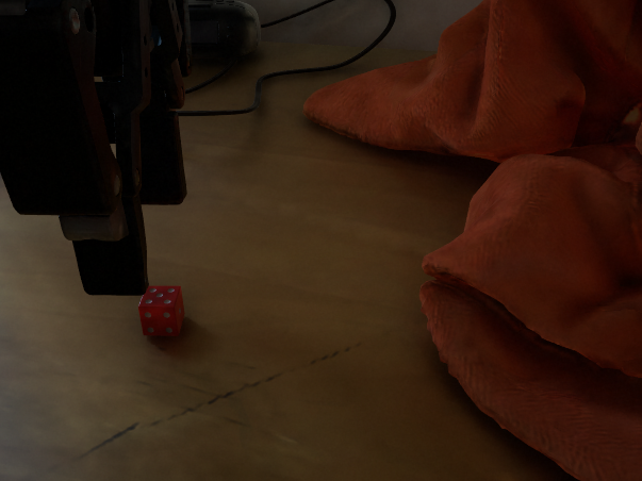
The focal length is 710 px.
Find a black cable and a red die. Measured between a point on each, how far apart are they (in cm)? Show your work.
Black cable: pixel (392, 15), depth ≈ 54.0 cm
Red die: pixel (168, 319), depth ≈ 27.1 cm
Difference in the image plane ≈ 24.3 cm
Depth difference = 54.0 - 27.1 = 26.9 cm
Distance = √(difference in the image plane² + depth difference²) = √(24.3² + 26.9²) = 36.3 cm
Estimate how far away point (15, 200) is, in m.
0.186
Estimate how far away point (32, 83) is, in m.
0.161
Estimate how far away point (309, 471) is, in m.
0.214
